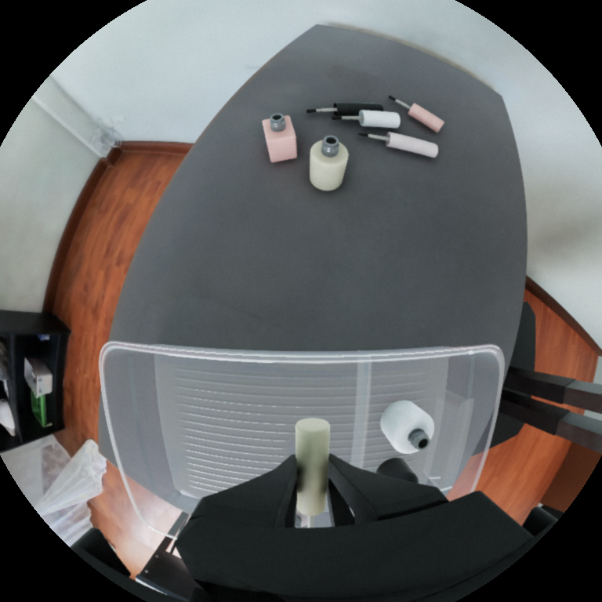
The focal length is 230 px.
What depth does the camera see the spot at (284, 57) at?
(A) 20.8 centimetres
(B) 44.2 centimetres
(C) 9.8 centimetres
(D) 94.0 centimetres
(A) 20.8 centimetres
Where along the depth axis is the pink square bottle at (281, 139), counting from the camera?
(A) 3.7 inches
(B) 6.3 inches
(B) 6.3 inches
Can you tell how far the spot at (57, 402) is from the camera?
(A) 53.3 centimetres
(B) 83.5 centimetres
(B) 83.5 centimetres
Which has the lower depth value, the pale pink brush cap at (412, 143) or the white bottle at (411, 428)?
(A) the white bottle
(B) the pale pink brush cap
(A) the white bottle
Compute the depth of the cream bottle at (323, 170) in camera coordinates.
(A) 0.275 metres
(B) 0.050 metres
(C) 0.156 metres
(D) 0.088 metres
(C) 0.156 metres
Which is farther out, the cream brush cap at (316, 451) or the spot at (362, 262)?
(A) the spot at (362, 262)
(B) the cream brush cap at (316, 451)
(A) the spot at (362, 262)
